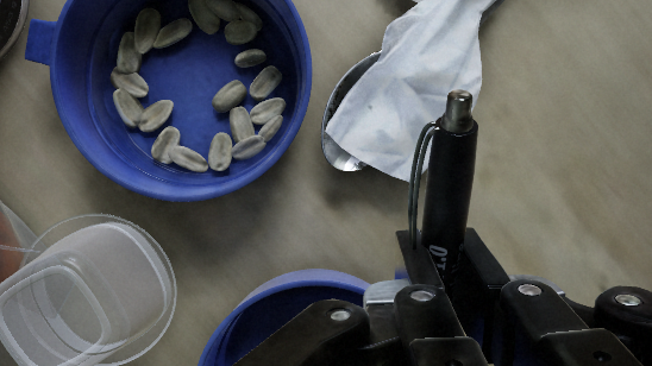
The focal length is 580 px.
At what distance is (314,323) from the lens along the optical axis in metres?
0.113

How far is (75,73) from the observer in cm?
25.5

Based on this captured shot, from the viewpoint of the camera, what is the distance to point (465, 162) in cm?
13.2

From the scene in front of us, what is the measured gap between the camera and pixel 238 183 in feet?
0.794

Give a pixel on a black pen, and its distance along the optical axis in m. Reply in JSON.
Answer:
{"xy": [450, 161], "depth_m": 0.131}

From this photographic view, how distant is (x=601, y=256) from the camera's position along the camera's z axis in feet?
0.971

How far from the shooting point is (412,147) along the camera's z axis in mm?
271

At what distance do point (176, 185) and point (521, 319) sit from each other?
0.188 meters

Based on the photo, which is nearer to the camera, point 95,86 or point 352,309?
point 352,309

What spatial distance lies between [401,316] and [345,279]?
0.143m

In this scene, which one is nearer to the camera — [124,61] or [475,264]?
[475,264]

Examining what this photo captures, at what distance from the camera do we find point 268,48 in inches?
11.15

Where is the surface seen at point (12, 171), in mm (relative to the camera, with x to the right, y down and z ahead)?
(-157, -6, 290)

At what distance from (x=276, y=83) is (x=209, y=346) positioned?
0.126 meters

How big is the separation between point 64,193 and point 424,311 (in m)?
0.232

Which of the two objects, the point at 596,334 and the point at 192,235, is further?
the point at 192,235

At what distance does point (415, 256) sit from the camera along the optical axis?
0.483 feet

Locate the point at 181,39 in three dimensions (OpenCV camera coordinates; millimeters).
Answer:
(-70, -69, 283)

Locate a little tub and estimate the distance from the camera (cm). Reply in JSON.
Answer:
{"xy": [61, 325], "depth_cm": 23.1}

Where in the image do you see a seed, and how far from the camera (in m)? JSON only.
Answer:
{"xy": [181, 27], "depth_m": 0.276}
